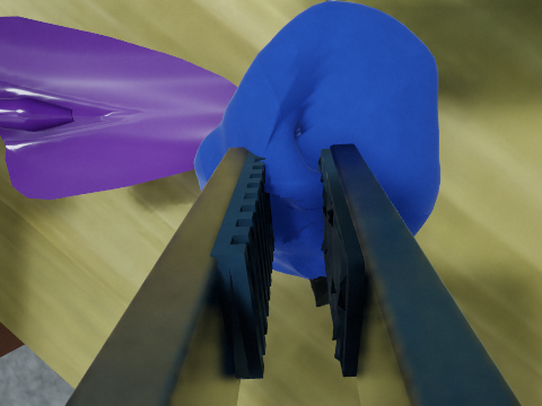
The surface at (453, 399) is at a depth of 0.8 inches.
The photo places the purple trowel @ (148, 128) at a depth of 5.6 inches.
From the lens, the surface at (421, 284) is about 1.2 inches away.
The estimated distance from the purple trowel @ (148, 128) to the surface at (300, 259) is 3.7 inches.
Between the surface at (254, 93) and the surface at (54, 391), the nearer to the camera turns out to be the surface at (254, 93).
